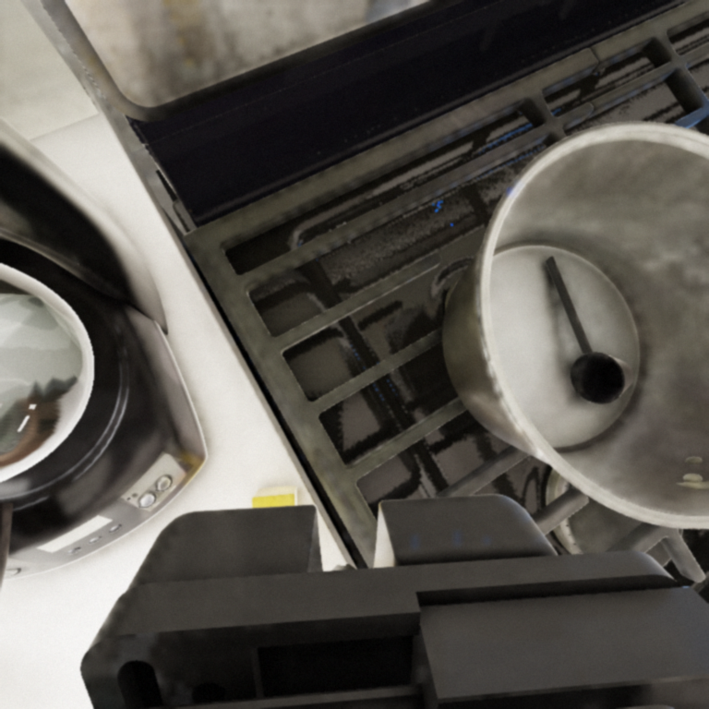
1. I'd like the distance from the camera to the dark coffee scoop at column 606, row 381.
A: 652 millimeters B: 160 millimeters C: 408 millimeters D: 255 millimeters
D
2. the depth at point column 552, row 272?
A: 383 millimeters B: 260 millimeters
B
3. Give me the direct distance from the dark coffee scoop at column 606, row 381 to point column 445, row 584.
A: 168 millimeters B: 280 millimeters C: 101 millimeters D: 61 millimeters
B
4. Can you tell me which is farther away, point column 354, row 514 or point column 445, row 584?
A: point column 445, row 584 B: point column 354, row 514
B
5. What is the Euclidean distance between point column 215, row 500 and point column 633, row 24?
A: 1185 millimeters B: 596 millimeters
B
6. So how far away from us is point column 572, row 436 in this picture?
A: 250 millimeters B: 547 millimeters
A
7. Is the camera more than 20 millimeters away from point column 394, row 548?
A: No B: Yes
B
